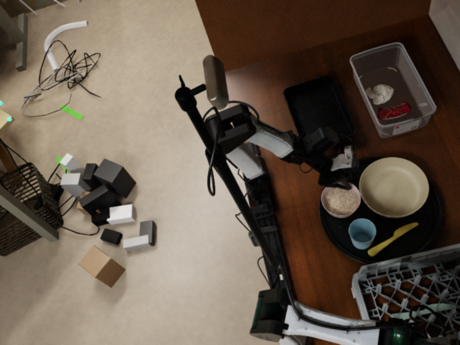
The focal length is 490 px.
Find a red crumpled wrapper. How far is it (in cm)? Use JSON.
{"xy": [390, 112], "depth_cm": 165.7}
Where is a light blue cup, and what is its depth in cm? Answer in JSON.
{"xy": [365, 234], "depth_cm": 149.5}
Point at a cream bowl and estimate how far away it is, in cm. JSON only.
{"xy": [390, 198], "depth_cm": 153.4}
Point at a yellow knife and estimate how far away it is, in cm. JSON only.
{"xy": [404, 230], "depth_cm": 147.4}
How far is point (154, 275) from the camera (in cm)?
238.5
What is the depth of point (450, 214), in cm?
148.0
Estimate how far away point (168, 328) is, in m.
2.250
